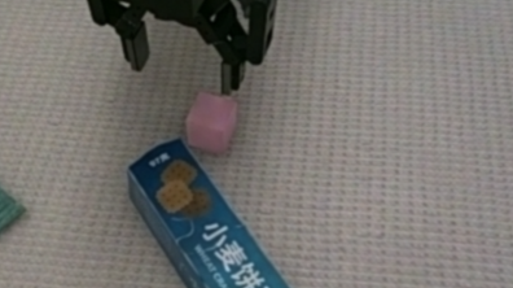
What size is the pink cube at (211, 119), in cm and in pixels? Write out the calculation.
True span ≈ 4.9 cm
Opposite edges: (203, 149), (218, 96)
Span in the image = √((218 - 203)² + (149 - 96)²) = 55 px
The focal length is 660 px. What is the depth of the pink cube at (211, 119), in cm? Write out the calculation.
Depth = focal length · true span / span in the image = 660 · 4.9 / 55 = 58.8 cm
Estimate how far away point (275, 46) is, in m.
0.659
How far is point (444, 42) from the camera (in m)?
0.656
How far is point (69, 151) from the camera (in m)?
0.594
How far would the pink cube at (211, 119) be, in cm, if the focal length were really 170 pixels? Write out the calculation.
Depth = focal length · true span / span in the image = 170 · 4.9 / 55 = 15.1 cm
